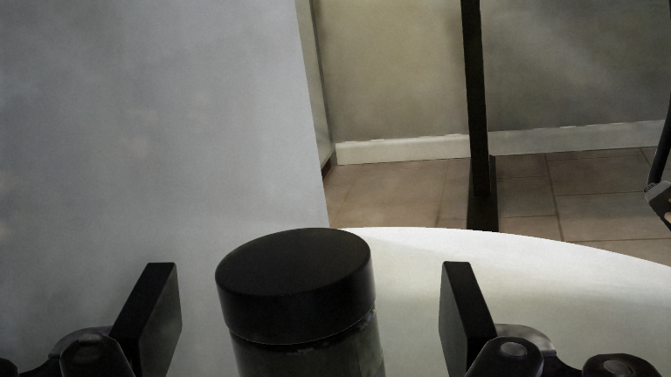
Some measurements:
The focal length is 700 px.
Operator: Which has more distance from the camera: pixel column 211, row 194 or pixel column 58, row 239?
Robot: pixel column 211, row 194
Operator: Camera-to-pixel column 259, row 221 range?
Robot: 330 mm
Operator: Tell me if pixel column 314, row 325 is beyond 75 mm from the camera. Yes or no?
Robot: yes
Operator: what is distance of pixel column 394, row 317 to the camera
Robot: 337 mm
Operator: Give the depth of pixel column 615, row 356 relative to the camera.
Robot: 134 mm
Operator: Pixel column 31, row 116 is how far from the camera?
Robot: 177 mm
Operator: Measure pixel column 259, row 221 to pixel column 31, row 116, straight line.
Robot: 162 mm
